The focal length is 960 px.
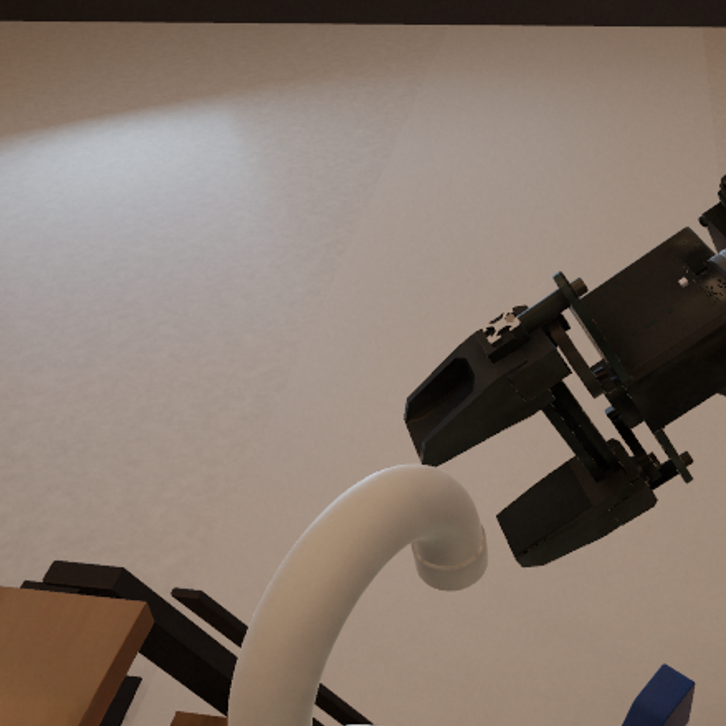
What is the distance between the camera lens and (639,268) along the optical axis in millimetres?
308

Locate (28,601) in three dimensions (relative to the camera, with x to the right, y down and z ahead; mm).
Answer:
(-156, 112, 449)

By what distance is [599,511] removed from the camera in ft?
1.018

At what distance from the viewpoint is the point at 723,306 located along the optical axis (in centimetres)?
27.7

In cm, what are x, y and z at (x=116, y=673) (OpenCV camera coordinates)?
(-10.9, 13.8, 41.9)

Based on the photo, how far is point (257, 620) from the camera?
0.672 feet

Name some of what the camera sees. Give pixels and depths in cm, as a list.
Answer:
- faucet spout (336, 564): 20.5 cm

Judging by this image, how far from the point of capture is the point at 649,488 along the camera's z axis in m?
0.310

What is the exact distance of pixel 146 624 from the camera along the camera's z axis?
17.45 inches

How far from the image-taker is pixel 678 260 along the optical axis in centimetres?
30.0

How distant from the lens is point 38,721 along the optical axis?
39.5 cm

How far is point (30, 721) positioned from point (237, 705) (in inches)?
9.16
